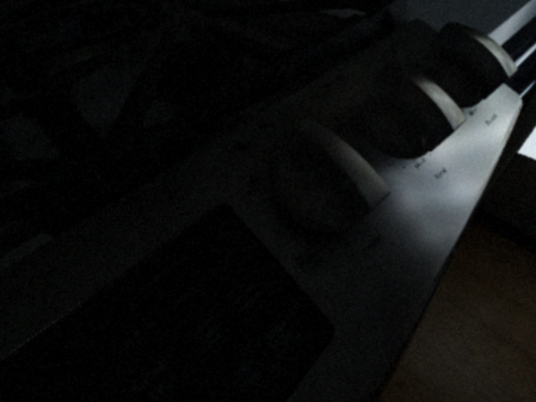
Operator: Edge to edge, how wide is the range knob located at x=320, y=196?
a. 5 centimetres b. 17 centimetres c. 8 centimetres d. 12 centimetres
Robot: a
